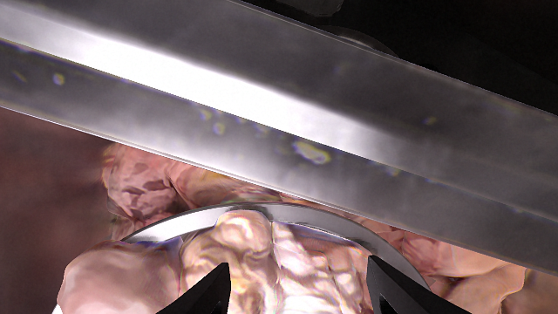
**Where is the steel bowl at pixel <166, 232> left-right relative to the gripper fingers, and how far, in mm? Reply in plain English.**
For the steel bowl at pixel <166, 232>: 95 mm to the left.

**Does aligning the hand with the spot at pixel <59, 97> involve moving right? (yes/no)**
No.

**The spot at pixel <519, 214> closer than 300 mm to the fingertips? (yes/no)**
Yes.

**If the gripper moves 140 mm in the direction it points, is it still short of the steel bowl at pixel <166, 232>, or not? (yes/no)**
No.

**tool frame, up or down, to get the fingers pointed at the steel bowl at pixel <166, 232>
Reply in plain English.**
To aim directly at the steel bowl at pixel <166, 232>, the end effector must shift, in its own frame, down.

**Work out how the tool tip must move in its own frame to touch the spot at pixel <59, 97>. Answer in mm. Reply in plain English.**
Measured from the fingertips in the tool frame, the spot at pixel <59, 97> lies 105 mm to the left, 71 mm up and 21 mm forward.

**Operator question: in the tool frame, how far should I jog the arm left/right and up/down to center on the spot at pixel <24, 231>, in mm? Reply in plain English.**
To line the gripper up with the spot at pixel <24, 231> in its own frame, it should move 216 mm to the left and 38 mm down.

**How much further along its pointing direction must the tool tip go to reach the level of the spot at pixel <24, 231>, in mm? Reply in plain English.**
About 75 mm.

